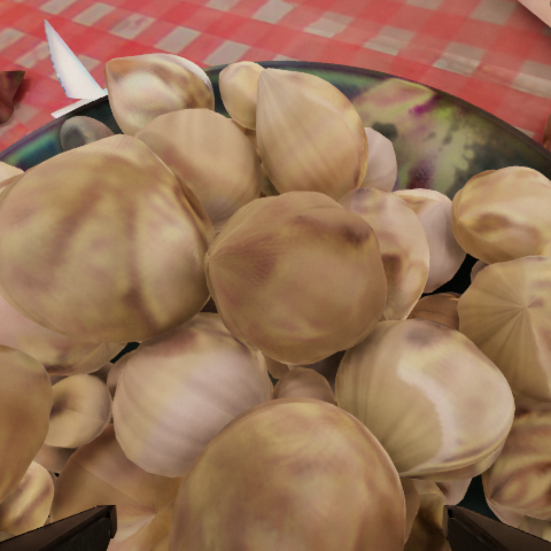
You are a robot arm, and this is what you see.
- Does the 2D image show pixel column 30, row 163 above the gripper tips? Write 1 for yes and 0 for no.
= 1
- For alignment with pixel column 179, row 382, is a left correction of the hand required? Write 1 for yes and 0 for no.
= 1
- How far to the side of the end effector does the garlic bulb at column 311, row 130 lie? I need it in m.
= right 0.008
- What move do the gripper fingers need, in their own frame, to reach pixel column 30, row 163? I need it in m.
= left 0.110 / up 0.082 / forward 0.101
